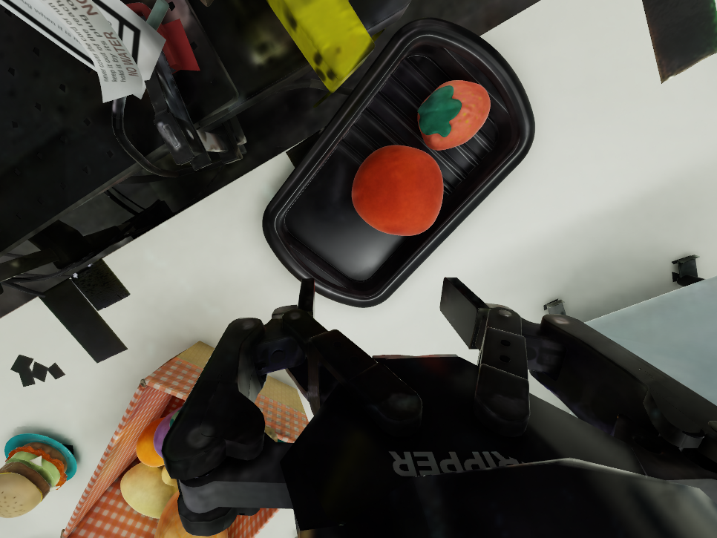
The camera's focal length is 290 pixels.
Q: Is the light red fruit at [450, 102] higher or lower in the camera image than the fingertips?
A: higher
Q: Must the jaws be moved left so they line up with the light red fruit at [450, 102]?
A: no
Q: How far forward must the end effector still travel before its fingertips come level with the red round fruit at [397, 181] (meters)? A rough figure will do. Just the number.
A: 0.07
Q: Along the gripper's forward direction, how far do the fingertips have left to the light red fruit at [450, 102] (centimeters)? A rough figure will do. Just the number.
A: 10
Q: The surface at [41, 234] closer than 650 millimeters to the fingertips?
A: yes
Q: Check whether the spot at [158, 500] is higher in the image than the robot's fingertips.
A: no
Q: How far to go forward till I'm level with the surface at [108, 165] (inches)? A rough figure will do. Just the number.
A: 4
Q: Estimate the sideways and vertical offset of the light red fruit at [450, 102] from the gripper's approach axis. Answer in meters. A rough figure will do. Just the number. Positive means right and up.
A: (0.07, 0.11)
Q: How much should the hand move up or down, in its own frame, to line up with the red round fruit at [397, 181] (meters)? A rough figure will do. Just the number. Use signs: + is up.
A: 0.06
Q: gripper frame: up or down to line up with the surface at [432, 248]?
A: down
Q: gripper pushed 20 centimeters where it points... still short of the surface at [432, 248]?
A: no
